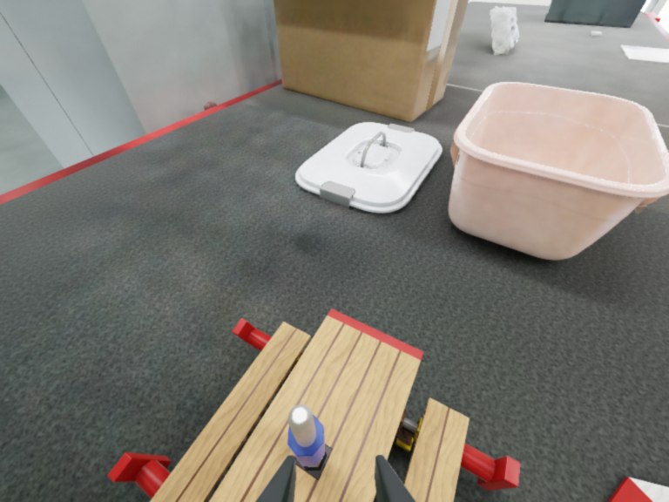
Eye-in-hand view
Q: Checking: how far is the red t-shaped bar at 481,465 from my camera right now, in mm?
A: 204 mm.
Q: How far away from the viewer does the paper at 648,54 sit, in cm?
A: 121.2 cm.
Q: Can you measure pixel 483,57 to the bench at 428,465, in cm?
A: 148.3 cm.
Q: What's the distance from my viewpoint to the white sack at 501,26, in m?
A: 1.216 m.
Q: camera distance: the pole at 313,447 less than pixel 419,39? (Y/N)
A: Y.
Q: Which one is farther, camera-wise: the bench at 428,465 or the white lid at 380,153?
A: The white lid.
